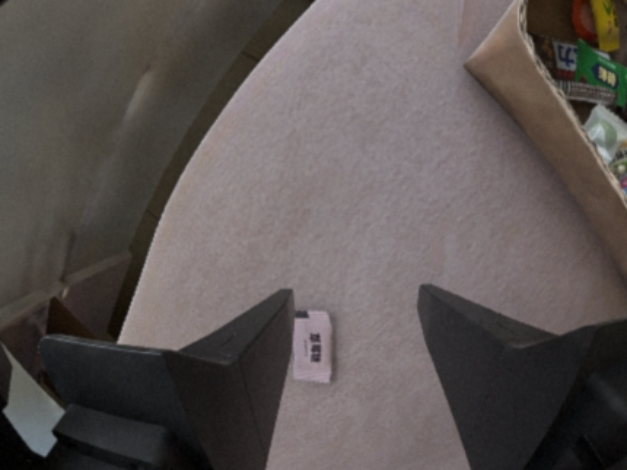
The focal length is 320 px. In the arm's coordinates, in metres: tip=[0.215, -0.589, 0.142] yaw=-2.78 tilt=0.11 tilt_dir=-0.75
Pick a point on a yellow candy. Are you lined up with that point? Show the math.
Yellow candy: at (608, 37)
Where the gripper would land: (353, 259)
Gap right in the image ~ 0.157 m
Gap up in the image ~ 0.134 m
Image right, in the arm's axes = (cos(yaw), sin(yaw)) = (cos(-2.78), sin(-2.78)) = (-0.935, -0.354)
Image up, in the arm's axes = (-sin(yaw), cos(yaw)) = (0.354, -0.935)
Move = gap right * image right + gap up * image up = 0.157 * (-0.935, -0.354) + 0.134 * (0.354, -0.935) = (-0.099, -0.181) m
New position = tip + move = (0.215, -0.589) + (-0.099, -0.181) = (0.116, -0.770) m
Length of the move = sqrt((-0.099)**2 + (-0.181)**2) = 0.206 m
Lined up (within 0.02 m)? 0.206 >= 0.02, so no
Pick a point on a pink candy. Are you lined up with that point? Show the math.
Pink candy: at (311, 340)
Where the gripper would land: (353, 259)
Gap right in the image ~ -0.024 m
Gap up in the image ~ -0.046 m
Image right, in the arm's axes = (cos(yaw), sin(yaw)) = (cos(-2.78), sin(-2.78)) = (-0.935, -0.354)
Image up, in the arm's axes = (-sin(yaw), cos(yaw)) = (0.354, -0.935)
Move = gap right * image right + gap up * image up = -0.024 * (-0.935, -0.354) + (-0.046) * (0.354, -0.935) = (0.006, 0.052) m
New position = tip + move = (0.215, -0.589) + (0.006, 0.052) = (0.221, -0.537) m
Length of the move = sqrt(0.006**2 + 0.052**2) = 0.052 m
Lined up (within 0.02 m)? 0.052 >= 0.02, so no
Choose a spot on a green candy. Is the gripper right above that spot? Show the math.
Green candy: at (598, 69)
Where the gripper would land: (353, 259)
Gap right in the image ~ 0.134 m
Gap up in the image ~ 0.106 m
Image right, in the arm's axes = (cos(yaw), sin(yaw)) = (cos(-2.78), sin(-2.78)) = (-0.935, -0.354)
Image up, in the arm's axes = (-sin(yaw), cos(yaw)) = (0.354, -0.935)
Move = gap right * image right + gap up * image up = 0.134 * (-0.935, -0.354) + 0.106 * (0.354, -0.935) = (-0.088, -0.147) m
New position = tip + move = (0.215, -0.589) + (-0.088, -0.147) = (0.127, -0.736) m
Length of the move = sqrt((-0.088)**2 + (-0.147)**2) = 0.171 m
Lined up (within 0.02 m)? 0.171 >= 0.02, so no
